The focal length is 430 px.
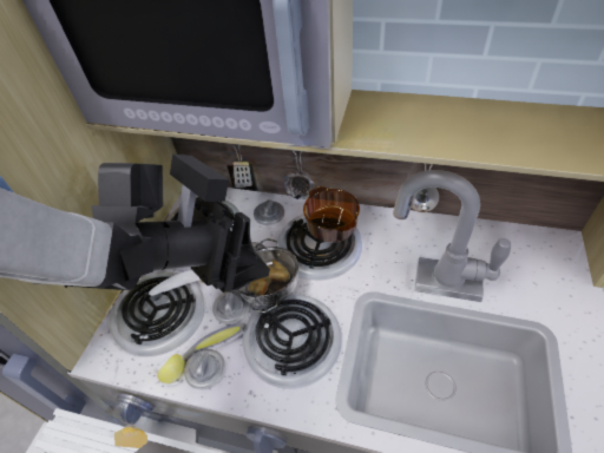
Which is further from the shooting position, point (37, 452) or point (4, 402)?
point (4, 402)

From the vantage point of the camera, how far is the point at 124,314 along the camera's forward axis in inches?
24.08

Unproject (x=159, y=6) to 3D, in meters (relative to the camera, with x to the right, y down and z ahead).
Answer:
(-0.134, -0.208, 0.408)

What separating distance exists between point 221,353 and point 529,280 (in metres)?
0.448

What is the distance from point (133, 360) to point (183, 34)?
418 mm

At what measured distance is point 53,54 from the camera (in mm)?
474

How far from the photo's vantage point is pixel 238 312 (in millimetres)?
614

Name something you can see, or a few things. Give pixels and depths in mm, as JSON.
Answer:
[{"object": "panel knob", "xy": [130, 409], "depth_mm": 588}, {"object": "silver metal pot", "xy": [281, 291], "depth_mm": 596}, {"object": "tap lever", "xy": [499, 250], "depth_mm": 547}, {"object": "tap spout", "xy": [409, 184], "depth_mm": 514}, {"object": "clear brown orange pot", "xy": [330, 205], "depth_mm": 718}, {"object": "stove knob", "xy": [207, 368], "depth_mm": 557}]

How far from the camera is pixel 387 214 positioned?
727mm

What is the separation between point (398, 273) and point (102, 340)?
0.437 meters

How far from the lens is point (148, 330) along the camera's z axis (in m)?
0.591

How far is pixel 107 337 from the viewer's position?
2.002 feet

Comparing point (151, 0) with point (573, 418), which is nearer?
point (151, 0)

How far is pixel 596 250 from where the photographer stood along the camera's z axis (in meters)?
0.613

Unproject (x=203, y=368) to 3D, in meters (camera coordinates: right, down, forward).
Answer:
(-0.125, 0.181, 0.549)

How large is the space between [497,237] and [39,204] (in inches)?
24.31

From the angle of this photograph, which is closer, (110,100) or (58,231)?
(58,231)

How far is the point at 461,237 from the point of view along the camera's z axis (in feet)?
1.782
